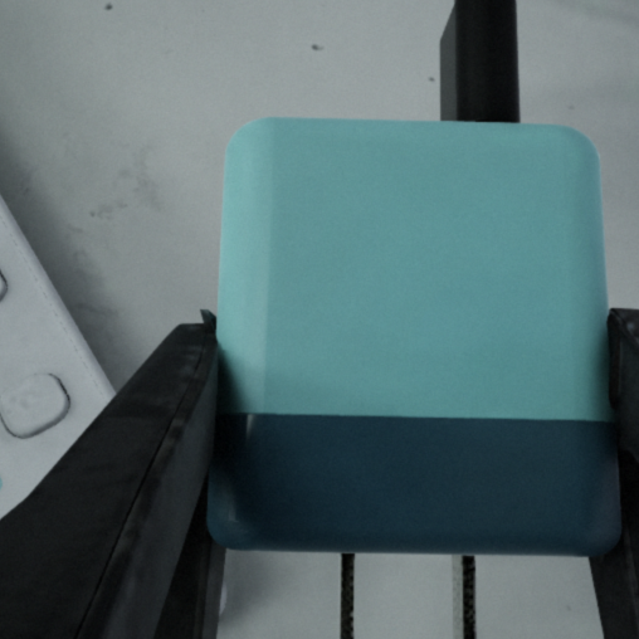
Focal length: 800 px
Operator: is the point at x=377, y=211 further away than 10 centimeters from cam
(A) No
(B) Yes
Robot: (A)
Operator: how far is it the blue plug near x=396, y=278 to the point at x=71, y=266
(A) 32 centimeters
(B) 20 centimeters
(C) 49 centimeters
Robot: (B)
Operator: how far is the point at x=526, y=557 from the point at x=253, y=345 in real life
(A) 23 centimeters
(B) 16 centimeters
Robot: (B)
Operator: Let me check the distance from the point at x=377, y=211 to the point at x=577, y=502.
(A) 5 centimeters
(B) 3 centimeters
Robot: (B)
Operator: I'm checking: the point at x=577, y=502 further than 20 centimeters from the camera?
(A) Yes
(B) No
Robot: (B)
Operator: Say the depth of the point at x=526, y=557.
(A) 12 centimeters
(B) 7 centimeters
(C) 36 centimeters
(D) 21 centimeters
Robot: (D)
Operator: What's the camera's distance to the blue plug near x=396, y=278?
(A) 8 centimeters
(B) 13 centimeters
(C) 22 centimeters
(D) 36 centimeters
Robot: (A)
